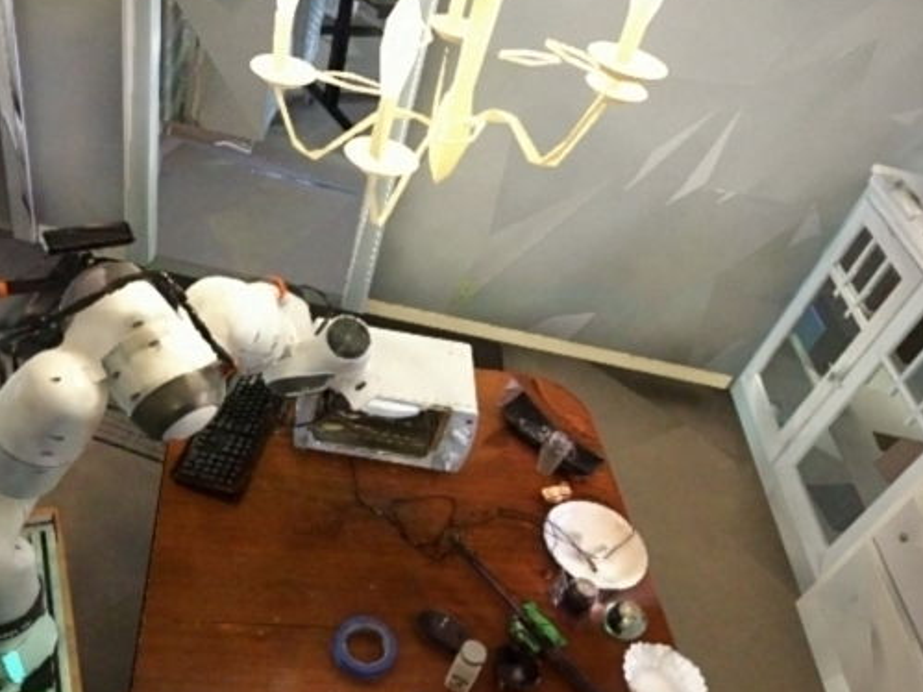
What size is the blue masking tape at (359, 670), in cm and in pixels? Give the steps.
Actual size ≈ 10.7 cm
Edges: (342, 625), (386, 669)
Size in pixels = √((386 - 342)² + (669 - 625)²) = 62 px
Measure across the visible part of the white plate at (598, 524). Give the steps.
Actual size ≈ 22.2 cm
Edges: (556, 506), (634, 584)
Size in pixels = √((634 - 556)² + (584 - 506)²) = 110 px
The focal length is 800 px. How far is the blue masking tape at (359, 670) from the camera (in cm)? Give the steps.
Distance from the camera = focal length × actual size / size in pixels = 800 × 10.7 / 62 = 138.1 cm
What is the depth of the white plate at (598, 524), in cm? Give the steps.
Distance from the camera = focal length × actual size / size in pixels = 800 × 22.2 / 110 = 161.5 cm
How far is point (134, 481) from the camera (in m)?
2.574
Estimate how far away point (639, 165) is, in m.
2.926
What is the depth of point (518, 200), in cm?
306.2
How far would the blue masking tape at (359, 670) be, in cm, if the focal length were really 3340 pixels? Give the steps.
Distance from the camera = focal length × actual size / size in pixels = 3340 × 10.7 / 62 = 576.4 cm
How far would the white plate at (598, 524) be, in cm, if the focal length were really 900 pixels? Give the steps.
Distance from the camera = focal length × actual size / size in pixels = 900 × 22.2 / 110 = 181.6 cm
